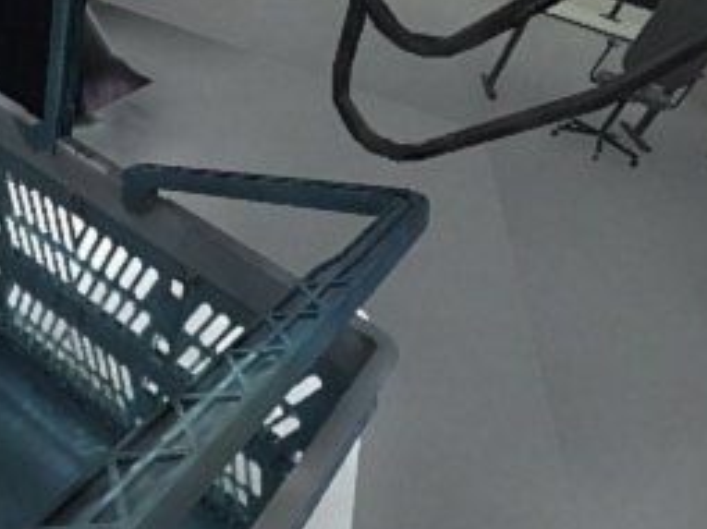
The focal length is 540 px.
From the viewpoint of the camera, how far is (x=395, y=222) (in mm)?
211

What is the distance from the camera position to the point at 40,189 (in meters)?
0.33

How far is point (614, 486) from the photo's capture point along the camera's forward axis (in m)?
1.76

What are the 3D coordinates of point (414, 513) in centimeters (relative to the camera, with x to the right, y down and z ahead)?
(13.7, 63.7, 139.3)

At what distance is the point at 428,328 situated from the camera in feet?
6.66

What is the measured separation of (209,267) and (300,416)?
10.5 cm

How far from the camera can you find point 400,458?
4.966 ft

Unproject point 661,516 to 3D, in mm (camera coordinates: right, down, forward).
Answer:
(852, 736, 1736)

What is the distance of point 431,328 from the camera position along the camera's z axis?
203.7 cm

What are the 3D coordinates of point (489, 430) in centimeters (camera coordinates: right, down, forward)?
(38.7, 51.4, 173.6)

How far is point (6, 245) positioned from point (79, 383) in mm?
132

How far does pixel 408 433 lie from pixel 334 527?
1.20 metres

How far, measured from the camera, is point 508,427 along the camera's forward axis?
1780 mm

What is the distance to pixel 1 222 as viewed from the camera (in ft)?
1.18

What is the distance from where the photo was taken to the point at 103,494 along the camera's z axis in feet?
0.30

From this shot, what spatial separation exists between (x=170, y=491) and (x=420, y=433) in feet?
5.26

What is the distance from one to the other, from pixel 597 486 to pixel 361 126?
179.5cm
